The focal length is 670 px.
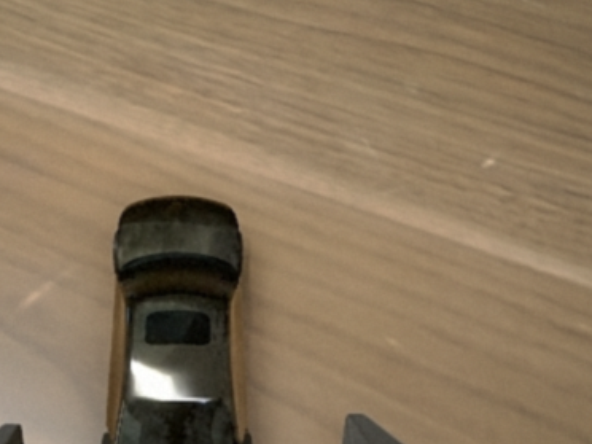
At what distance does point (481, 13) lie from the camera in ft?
0.719

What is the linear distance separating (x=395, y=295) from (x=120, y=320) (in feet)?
0.217

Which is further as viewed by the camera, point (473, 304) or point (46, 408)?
point (473, 304)

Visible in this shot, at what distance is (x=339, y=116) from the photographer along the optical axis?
0.189 m

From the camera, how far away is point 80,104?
17.8 cm

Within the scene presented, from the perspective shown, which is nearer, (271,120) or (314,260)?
(314,260)

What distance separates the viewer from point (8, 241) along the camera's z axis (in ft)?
0.506

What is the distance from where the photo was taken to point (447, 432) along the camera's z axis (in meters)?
0.149

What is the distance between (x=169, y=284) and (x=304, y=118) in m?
0.073

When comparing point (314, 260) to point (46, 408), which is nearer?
point (46, 408)

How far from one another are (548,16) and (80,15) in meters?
0.146

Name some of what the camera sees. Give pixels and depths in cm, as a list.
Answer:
- black toy car (167,357): 12.4 cm

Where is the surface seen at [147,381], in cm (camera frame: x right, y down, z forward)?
(-2.8, 3.0, 12.2)

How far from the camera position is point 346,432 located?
11.1 cm

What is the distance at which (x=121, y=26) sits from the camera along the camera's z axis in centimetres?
19.5

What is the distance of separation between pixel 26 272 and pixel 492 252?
11.4 centimetres

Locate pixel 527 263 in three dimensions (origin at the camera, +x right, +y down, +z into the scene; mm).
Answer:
(56, 10, 174)

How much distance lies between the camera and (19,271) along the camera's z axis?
0.151 m
